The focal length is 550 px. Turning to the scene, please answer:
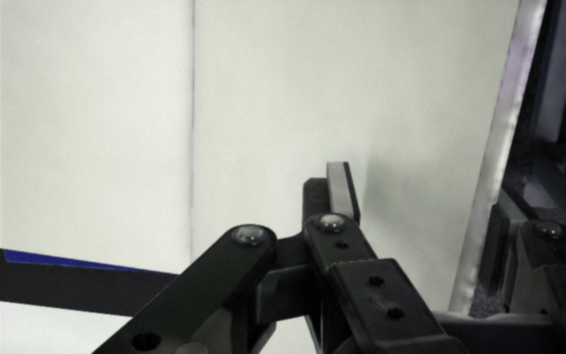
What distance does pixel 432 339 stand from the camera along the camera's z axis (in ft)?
0.256

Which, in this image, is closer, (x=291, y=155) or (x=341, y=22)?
(x=341, y=22)

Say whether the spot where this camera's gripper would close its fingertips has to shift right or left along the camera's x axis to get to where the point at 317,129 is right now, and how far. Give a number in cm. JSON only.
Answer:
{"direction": "left", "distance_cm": 2.4}

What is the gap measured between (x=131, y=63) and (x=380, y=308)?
23.1 cm

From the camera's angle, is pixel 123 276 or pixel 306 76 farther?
pixel 123 276

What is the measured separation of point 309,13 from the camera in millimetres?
188

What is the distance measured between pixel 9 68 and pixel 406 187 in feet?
0.770

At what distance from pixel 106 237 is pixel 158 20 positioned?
132mm

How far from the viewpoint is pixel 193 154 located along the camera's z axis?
0.295 meters

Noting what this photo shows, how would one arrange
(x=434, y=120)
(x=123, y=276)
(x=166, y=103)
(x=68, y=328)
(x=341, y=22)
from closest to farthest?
(x=434, y=120) → (x=341, y=22) → (x=166, y=103) → (x=123, y=276) → (x=68, y=328)

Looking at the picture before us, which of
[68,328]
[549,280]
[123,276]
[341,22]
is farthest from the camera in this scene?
[68,328]

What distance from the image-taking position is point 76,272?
43.3 centimetres

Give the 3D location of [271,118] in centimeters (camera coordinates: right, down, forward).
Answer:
(-0.4, -2.3, 21.9)

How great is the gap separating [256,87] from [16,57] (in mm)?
148

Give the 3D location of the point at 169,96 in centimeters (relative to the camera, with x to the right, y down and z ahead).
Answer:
(-6.0, -4.2, 28.8)

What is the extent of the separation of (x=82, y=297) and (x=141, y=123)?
0.210 m

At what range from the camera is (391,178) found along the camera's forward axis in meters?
0.166

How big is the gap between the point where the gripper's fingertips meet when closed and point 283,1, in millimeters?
83

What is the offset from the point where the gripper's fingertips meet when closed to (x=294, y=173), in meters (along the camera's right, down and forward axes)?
(-0.032, -0.006, 0.042)

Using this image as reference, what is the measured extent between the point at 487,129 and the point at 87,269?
36.8 cm

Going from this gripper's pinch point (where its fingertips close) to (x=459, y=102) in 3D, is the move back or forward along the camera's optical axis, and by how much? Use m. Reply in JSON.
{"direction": "back", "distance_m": 0.030}

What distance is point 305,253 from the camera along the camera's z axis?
0.122m

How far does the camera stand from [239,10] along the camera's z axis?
229 millimetres

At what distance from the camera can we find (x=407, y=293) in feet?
0.299

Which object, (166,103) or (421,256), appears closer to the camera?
(421,256)

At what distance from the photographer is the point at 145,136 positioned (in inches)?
11.74

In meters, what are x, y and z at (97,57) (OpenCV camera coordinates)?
(-0.096, -0.062, 0.285)
